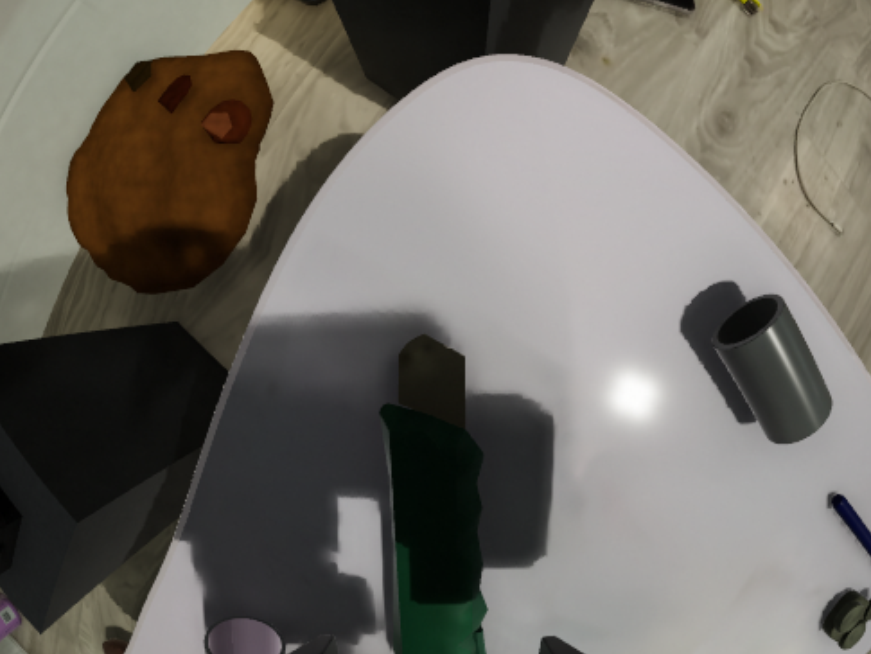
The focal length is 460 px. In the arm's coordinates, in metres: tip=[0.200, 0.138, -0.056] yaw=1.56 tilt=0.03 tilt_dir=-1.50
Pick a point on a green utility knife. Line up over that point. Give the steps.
Green utility knife: at (444, 503)
Spot straight below the gripper: (442, 581)
Offset right in the picture: about 0.001 m
Offset up in the picture: about 0.030 m
Picture right, in the arm's axes = (cos(yaw), sin(yaw)) = (cos(1.56), sin(1.56)) = (0.011, 1.000)
Picture up, in the arm's axes = (-sin(yaw), cos(yaw)) = (-1.000, 0.011)
Move = offset right * picture right + offset up * picture up = 0.001 * (0.011, 1.000) + 0.030 * (-1.000, 0.011) = (-0.030, 0.001) m
New position = tip + move = (0.200, 0.138) + (-0.030, 0.001) = (0.170, 0.139) m
Length of the move = sqrt((-0.030)^2 + 0.001^2) = 0.030 m
Lined up before moving (within 0.02 m)? 0.030 >= 0.02, so no
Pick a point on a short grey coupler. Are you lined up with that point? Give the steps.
Short grey coupler: at (782, 358)
Spot straight below the gripper: (442, 581)
Offset right in the picture: about 0.110 m
Offset up in the picture: about 0.079 m
Picture right, in the arm's axes = (cos(yaw), sin(yaw)) = (cos(1.56), sin(1.56)) = (0.011, 1.000)
Picture up, in the arm's axes = (-sin(yaw), cos(yaw)) = (-1.000, 0.011)
Move = offset right * picture right + offset up * picture up = 0.110 * (0.011, 1.000) + 0.079 * (-1.000, 0.011) = (-0.078, 0.111) m
New position = tip + move = (0.200, 0.138) + (-0.078, 0.111) = (0.122, 0.249) m
Length of the move = sqrt((-0.078)^2 + 0.111^2) = 0.136 m
Lined up (within 0.02 m)? 0.136 >= 0.02, so no
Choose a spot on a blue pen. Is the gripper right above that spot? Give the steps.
Blue pen: at (870, 545)
Spot straight below the gripper: (442, 581)
Offset right in the picture: about 0.222 m
Offset up in the picture: about -0.019 m (as if seen from straight overhead; perspective puts the point's pixel above the landing spot)
Picture right, in the arm's axes = (cos(yaw), sin(yaw)) = (cos(1.56), sin(1.56)) = (0.011, 1.000)
Picture up, in the arm's axes = (-sin(yaw), cos(yaw)) = (-1.000, 0.011)
Move = offset right * picture right + offset up * picture up = 0.222 * (0.011, 1.000) + (-0.019) * (-1.000, 0.011) = (0.021, 0.222) m
New position = tip + move = (0.200, 0.138) + (0.021, 0.222) = (0.221, 0.360) m
Length of the move = sqrt(0.021^2 + 0.222^2) = 0.223 m
Lined up (within 0.02 m)? 0.223 >= 0.02, so no
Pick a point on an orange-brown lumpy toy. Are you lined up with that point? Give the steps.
Orange-brown lumpy toy: at (162, 169)
Spot straight below the gripper: (442, 581)
Offset right in the picture: about -0.242 m
Offset up in the picture: about 0.215 m
Picture right, in the arm's axes = (cos(yaw), sin(yaw)) = (cos(1.56), sin(1.56)) = (0.011, 1.000)
Picture up, in the arm's axes = (-sin(yaw), cos(yaw)) = (-1.000, 0.011)
Move = offset right * picture right + offset up * picture up = -0.242 * (0.011, 1.000) + 0.215 * (-1.000, 0.011) = (-0.218, -0.240) m
New position = tip + move = (0.200, 0.138) + (-0.218, -0.240) = (-0.018, -0.102) m
Length of the move = sqrt((-0.218)^2 + (-0.240)^2) = 0.324 m
Lined up (within 0.02 m)? 0.324 >= 0.02, so no
